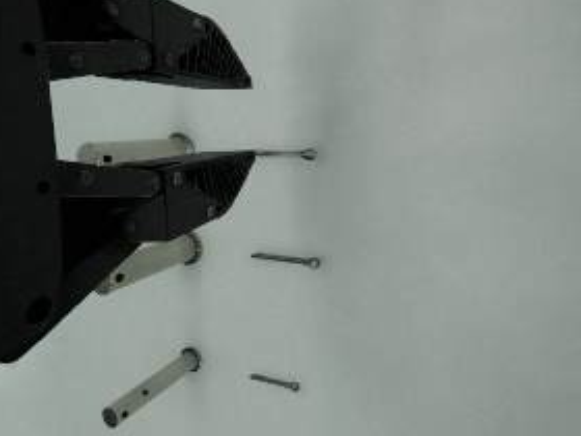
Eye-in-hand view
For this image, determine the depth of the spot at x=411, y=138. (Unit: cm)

20.6 cm

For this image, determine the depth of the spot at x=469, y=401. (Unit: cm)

22.5 cm

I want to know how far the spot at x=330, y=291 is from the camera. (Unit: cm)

26.1 cm

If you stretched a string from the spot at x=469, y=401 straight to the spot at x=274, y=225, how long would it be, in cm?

16.1 cm

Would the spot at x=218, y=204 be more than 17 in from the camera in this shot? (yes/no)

no

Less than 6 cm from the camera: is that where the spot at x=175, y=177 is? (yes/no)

no

